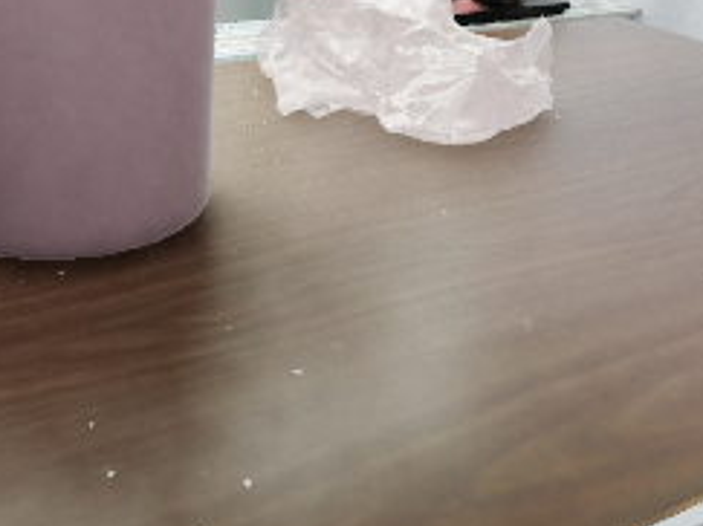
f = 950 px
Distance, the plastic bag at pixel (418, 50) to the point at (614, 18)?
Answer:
~50.5 cm
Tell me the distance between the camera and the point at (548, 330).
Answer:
~53.4 cm
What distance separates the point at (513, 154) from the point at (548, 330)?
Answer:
~27.5 cm
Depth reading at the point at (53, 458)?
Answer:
~41.6 cm
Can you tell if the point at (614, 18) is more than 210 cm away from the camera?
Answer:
no
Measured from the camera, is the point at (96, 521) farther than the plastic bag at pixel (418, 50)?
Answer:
no
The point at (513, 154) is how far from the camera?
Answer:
~77.7 cm
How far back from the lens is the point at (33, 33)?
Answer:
~49.8 cm
